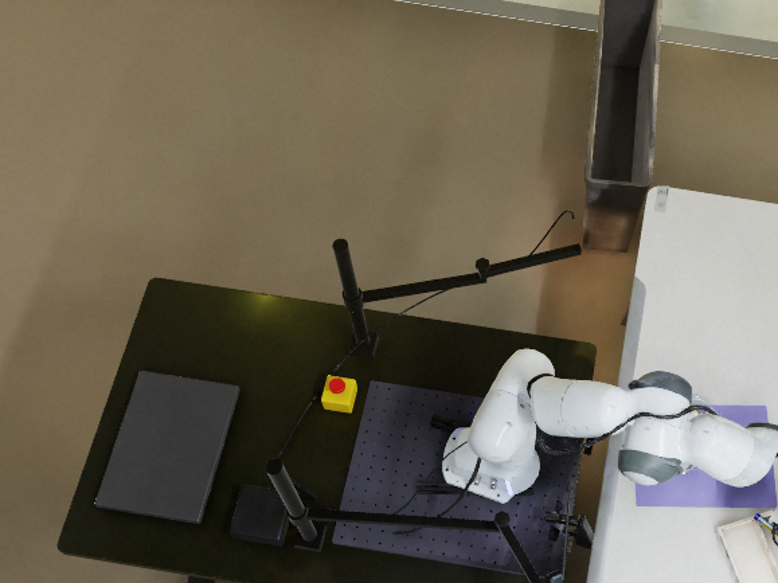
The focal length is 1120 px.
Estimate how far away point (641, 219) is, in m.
3.787
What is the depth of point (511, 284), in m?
3.685
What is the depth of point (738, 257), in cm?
289.7
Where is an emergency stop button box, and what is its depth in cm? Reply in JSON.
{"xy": [335, 392], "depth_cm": 263.4}
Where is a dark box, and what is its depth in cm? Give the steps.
Location: (255, 516)
Edges: (256, 542), (266, 487)
Apparent size = sqrt((266 - 256)**2 + (542 - 487)**2) = 56 px
Real size ~ 12.6 cm
Distance from the camera = focal length * real size / apparent size = 1120 * 12.6 / 56 = 252.0 cm
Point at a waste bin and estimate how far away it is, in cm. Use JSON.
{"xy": [634, 120], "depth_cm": 393.8}
